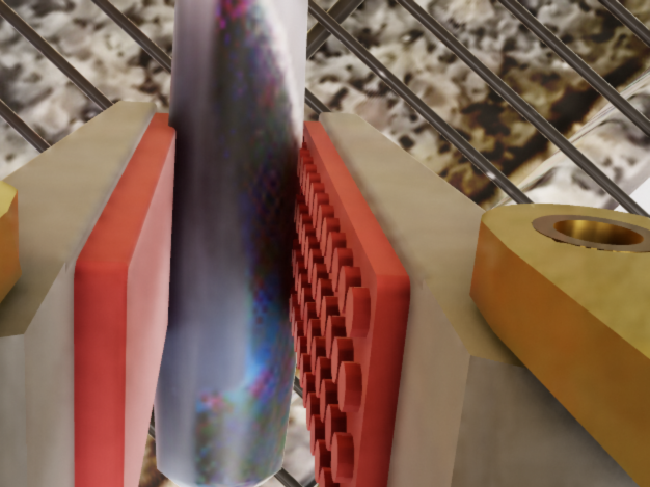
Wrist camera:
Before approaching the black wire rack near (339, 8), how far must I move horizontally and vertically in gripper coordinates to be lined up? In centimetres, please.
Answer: right by 3.1 centimetres; up by 1.6 centimetres
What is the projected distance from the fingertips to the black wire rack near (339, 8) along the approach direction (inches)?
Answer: about 6.2 inches
